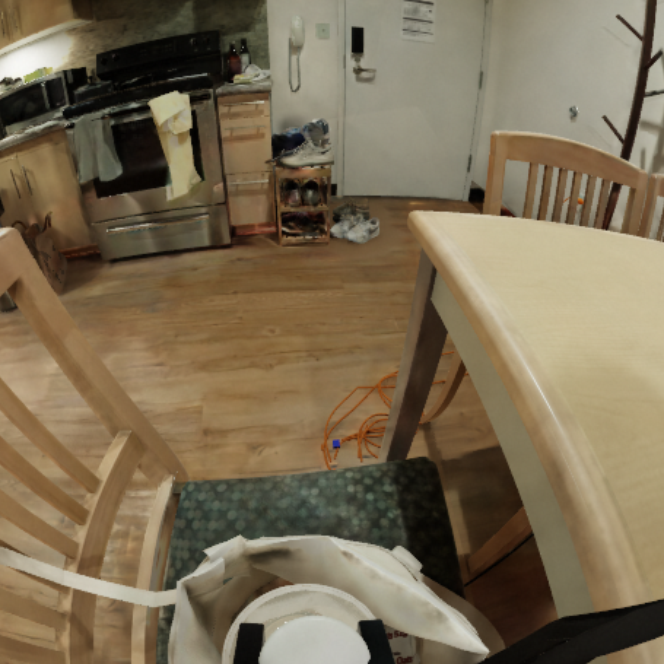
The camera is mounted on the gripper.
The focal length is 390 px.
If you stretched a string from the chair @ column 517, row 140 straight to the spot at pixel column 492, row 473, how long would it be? about 35.0 inches
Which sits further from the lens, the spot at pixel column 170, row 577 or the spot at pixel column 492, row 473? the spot at pixel column 492, row 473
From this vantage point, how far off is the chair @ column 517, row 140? about 25.5 inches
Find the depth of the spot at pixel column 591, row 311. about 14.4 inches
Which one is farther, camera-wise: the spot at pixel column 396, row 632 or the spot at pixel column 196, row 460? the spot at pixel column 196, row 460
